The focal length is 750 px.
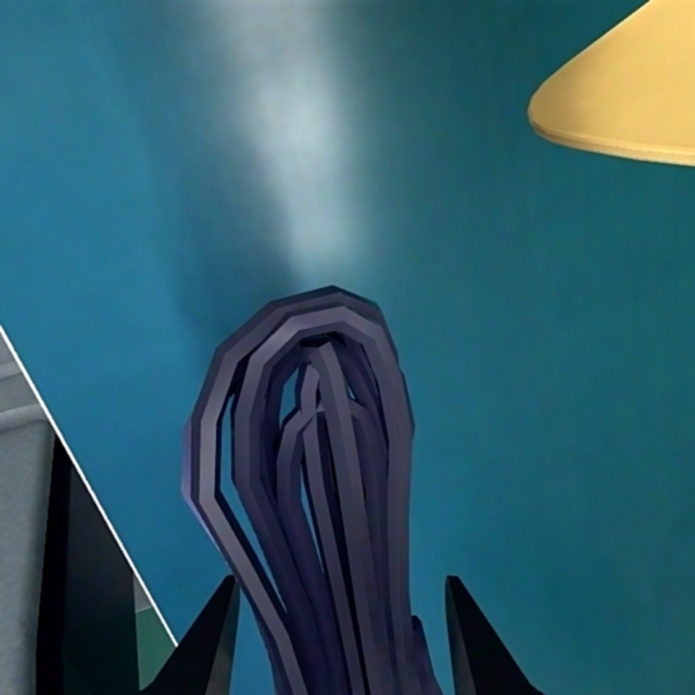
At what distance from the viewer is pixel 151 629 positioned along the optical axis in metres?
1.310

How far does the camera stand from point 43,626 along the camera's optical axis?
20.22 inches

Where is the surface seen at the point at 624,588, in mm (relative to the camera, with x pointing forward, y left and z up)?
(326, -120, -104)

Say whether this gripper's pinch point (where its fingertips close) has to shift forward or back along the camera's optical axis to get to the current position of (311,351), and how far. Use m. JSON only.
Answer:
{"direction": "back", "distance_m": 0.032}

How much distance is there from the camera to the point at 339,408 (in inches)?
3.74

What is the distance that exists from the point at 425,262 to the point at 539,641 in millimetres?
195

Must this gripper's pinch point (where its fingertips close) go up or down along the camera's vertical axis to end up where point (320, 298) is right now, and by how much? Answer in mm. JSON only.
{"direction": "up", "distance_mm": 47}

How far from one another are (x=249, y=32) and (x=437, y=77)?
0.052 m

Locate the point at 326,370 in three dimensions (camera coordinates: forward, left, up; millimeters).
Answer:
(94, 3, -3)

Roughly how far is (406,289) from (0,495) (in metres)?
0.497

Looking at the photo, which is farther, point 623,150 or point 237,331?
point 237,331

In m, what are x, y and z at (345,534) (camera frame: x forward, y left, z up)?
(0.101, 0.000, -0.025)

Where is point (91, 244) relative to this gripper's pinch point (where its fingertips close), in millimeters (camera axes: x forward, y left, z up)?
(89, 72, 70)

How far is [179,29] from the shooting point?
19.2 centimetres

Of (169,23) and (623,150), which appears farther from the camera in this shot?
(169,23)

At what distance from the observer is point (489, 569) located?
1.004ft

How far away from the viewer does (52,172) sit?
0.203 meters

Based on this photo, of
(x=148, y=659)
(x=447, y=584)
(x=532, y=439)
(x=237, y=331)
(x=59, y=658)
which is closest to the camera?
(x=237, y=331)

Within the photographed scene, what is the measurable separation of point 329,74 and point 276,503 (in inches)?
5.47

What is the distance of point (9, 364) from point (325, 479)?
72.5 cm

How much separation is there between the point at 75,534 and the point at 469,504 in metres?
0.436

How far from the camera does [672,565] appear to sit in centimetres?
32.4

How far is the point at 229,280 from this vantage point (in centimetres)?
22.7

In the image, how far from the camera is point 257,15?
193mm

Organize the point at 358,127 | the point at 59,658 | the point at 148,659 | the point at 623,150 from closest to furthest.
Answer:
the point at 623,150 < the point at 358,127 < the point at 59,658 < the point at 148,659

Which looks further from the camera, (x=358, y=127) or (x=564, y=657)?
(x=564, y=657)

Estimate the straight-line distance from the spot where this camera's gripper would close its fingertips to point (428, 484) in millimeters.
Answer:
157
